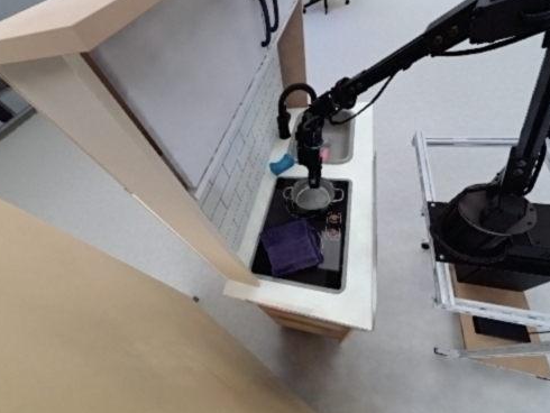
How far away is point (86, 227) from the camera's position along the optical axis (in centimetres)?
158.3

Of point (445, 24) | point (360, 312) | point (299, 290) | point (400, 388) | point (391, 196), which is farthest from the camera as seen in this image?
point (391, 196)

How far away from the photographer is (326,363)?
2.981 ft

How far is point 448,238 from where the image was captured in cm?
43.1

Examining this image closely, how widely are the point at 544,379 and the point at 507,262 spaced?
807mm

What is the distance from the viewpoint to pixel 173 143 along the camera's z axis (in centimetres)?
18.5

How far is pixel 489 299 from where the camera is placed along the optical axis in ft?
2.85

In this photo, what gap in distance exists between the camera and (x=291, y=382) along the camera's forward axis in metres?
0.89

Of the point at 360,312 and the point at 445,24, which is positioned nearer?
the point at 445,24

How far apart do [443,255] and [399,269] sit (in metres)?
0.72

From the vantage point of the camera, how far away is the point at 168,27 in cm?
17.0

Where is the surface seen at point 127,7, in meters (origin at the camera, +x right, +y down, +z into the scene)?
(-0.071, -0.095, 0.107)

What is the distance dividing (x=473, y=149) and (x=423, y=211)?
1.28 metres

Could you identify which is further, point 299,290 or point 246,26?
point 299,290

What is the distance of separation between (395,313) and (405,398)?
28.5 centimetres

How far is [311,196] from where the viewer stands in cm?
54.7

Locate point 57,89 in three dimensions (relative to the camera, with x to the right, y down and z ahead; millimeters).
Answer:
(-127, -68, 130)
